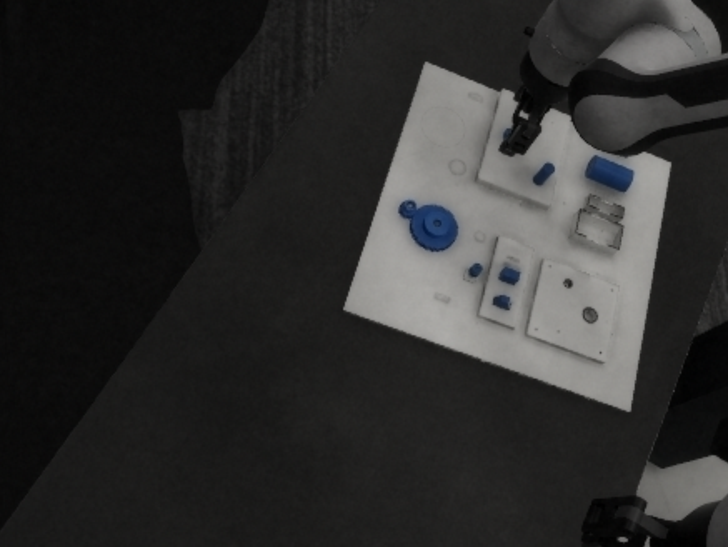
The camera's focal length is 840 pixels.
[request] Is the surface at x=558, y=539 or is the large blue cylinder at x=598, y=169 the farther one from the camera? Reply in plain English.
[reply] Of the pair the surface at x=558, y=539 and the large blue cylinder at x=598, y=169, the one farther out is the large blue cylinder at x=598, y=169.
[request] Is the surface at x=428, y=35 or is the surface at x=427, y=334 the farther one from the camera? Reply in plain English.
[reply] Of the pair the surface at x=428, y=35 and the surface at x=427, y=334, the one farther out is the surface at x=428, y=35.
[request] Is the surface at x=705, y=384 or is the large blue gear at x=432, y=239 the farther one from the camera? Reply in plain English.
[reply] Of the pair the surface at x=705, y=384 and the large blue gear at x=432, y=239, the one farther out is the surface at x=705, y=384.
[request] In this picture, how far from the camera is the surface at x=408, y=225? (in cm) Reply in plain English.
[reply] Along the camera's viewing axis, the surface at x=408, y=225 is 106.2 cm out.
